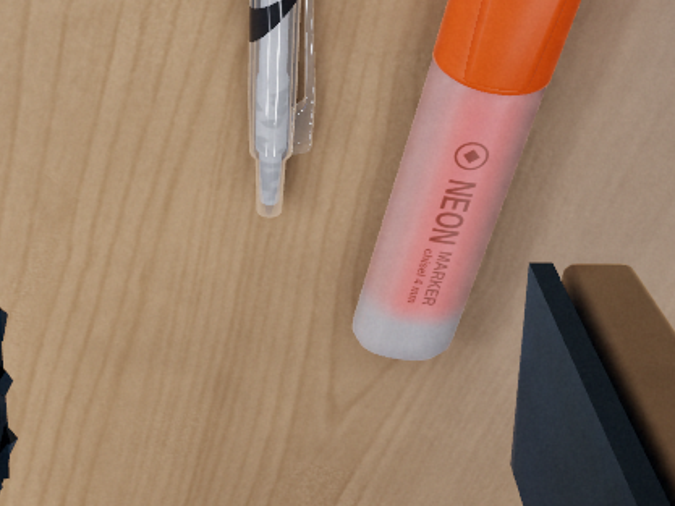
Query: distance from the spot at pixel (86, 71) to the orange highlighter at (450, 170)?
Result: About 7.8 centimeters.
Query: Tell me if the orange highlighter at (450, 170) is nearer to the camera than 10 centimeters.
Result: No.
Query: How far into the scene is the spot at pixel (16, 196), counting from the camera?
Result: About 30.2 centimeters.
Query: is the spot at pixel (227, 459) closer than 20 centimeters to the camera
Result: No.
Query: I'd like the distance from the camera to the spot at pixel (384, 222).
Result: About 30.1 centimeters.
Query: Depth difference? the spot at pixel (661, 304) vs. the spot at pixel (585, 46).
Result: About 4.5 centimeters.
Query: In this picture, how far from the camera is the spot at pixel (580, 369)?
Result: About 9.9 centimeters.
